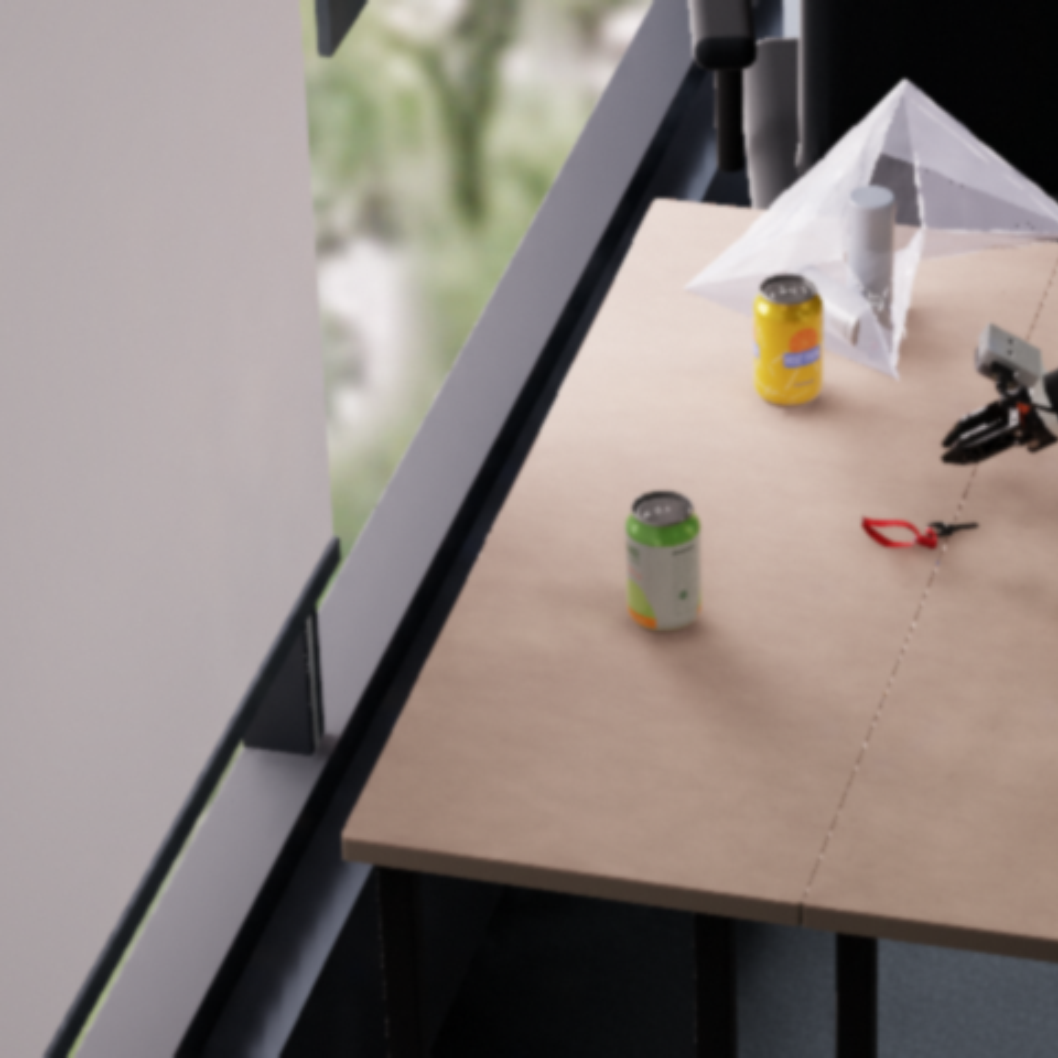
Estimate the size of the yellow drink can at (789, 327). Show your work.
True span ~ 12.6 cm
Edges: (789, 273), (789, 407)
Apparent span = 407 - 273 = 134 px
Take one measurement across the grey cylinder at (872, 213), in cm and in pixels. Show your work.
True span ~ 6.4 cm
Edges: (872, 185), (872, 250)
Apparent span = 250 - 185 = 65 px
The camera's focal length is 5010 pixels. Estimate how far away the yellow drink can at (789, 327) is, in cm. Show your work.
Distance from the camera = focal length * true span / apparent span = 5010 * 12.6 / 134 = 471.1 cm
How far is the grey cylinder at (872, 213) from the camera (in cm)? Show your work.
Distance from the camera = focal length * true span / apparent span = 5010 * 6.4 / 65 = 493.3 cm
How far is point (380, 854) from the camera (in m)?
4.14
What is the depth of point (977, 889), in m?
4.07
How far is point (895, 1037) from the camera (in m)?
5.17
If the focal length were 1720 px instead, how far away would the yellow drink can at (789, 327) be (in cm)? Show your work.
Distance from the camera = focal length * true span / apparent span = 1720 * 12.6 / 134 = 161.7 cm
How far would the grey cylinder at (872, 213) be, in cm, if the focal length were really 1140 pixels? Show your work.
Distance from the camera = focal length * true span / apparent span = 1140 * 6.4 / 65 = 112.2 cm
